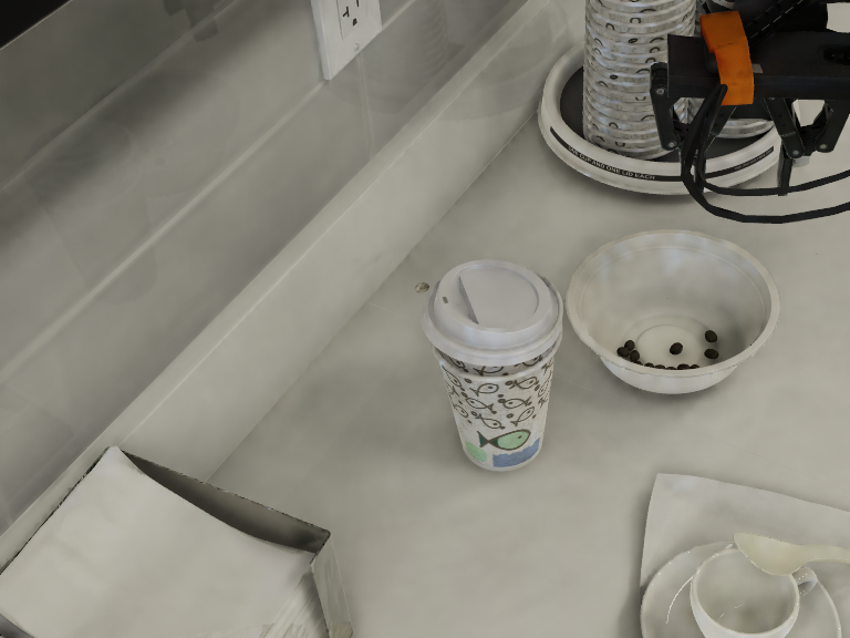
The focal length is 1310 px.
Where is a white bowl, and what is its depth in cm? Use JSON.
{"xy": [662, 309], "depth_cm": 102.7}
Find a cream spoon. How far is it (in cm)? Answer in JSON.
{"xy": [781, 559], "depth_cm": 79.4}
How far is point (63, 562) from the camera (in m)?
0.764
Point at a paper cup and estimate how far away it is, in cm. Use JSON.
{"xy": [497, 420], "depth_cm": 88.0}
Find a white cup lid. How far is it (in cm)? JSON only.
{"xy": [507, 307], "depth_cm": 84.4}
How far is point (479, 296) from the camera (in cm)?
85.0
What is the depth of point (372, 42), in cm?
97.2
